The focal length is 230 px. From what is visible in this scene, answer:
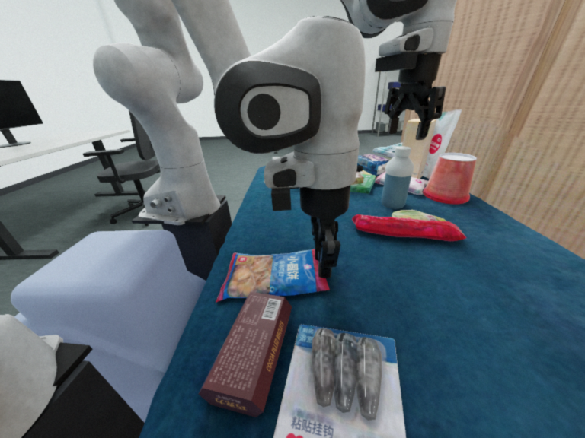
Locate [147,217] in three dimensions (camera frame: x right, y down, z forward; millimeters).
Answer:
(-401, -5, 624)

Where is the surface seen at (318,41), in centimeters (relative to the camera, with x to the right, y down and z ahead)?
(2.6, -17.4, 22.1)

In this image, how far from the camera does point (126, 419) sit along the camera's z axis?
0.360 m

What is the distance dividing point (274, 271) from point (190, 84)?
0.482 metres

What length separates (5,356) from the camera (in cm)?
23.7

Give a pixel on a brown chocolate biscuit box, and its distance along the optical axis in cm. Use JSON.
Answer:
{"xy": [258, 320], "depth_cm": 29.7}

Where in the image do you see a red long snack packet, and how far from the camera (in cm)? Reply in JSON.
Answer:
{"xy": [441, 230], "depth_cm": 47.1}

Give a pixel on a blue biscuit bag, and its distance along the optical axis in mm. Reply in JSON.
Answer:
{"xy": [285, 275], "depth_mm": 396}

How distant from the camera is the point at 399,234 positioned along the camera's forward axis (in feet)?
1.596

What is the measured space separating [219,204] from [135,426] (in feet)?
1.631

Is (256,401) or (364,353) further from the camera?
(364,353)

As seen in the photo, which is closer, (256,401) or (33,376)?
(256,401)

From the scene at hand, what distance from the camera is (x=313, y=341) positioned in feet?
0.957

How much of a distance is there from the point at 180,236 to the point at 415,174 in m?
0.787

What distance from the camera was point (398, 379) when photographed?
0.858 ft

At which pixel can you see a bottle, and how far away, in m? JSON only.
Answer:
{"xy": [401, 179], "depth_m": 0.577}

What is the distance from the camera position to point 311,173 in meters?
0.287

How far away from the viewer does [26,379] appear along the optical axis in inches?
9.71

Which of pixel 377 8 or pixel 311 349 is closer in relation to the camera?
pixel 311 349

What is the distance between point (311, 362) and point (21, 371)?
0.320 metres

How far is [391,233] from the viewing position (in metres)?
0.492
